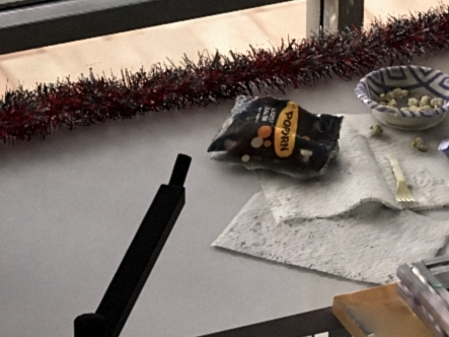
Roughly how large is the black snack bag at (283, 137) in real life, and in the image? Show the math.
Actual size ~ 16.3 cm
Endpoints: (222, 125), (339, 149)
Size in pixels = sqrt((339 - 222)**2 + (149 - 125)**2) = 119 px
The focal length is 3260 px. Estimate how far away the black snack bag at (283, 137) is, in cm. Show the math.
Depth = focal length * actual size / size in pixels = 3260 * 16.3 / 119 = 446.5 cm
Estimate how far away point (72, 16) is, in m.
4.704
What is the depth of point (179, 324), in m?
4.130
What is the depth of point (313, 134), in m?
4.473
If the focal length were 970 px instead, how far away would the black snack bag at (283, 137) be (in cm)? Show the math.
Depth = focal length * actual size / size in pixels = 970 * 16.3 / 119 = 132.9 cm
